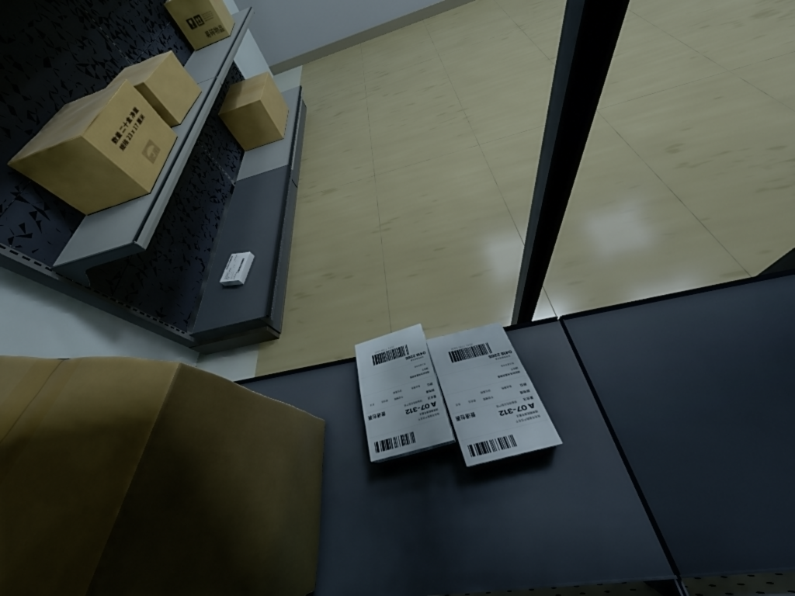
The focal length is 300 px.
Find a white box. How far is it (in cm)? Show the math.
Pixel: (418, 427)
Edges: (380, 336), (414, 453)
Span in the image = √((414 - 380)² + (453 - 336)²) = 122 px
True span ≈ 15.8 cm
Distance = focal length × true span / span in the image = 300 × 15.8 / 122 = 38.9 cm
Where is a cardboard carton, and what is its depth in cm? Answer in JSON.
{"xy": [93, 136], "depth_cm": 78.2}
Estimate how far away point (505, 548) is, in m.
0.312
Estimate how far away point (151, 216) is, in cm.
86.2
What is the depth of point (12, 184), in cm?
80.8
